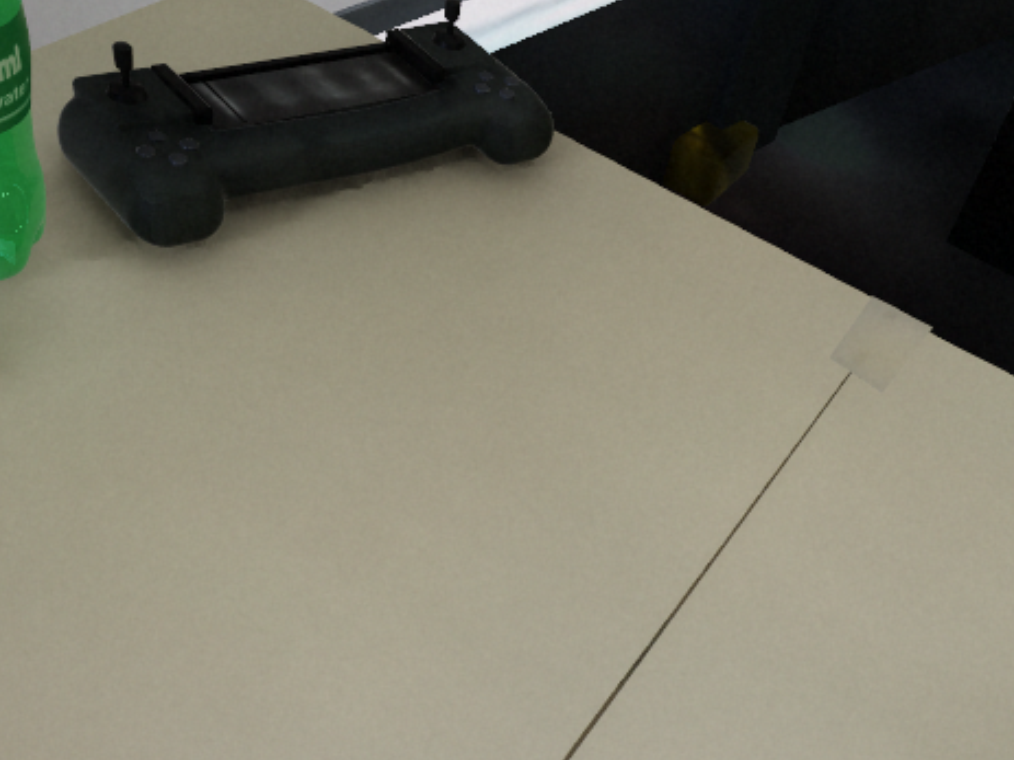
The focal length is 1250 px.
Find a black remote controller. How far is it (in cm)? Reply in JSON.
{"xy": [180, 130], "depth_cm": 51.5}
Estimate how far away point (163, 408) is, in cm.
45.8
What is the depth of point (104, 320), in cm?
48.0
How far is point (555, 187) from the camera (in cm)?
61.8
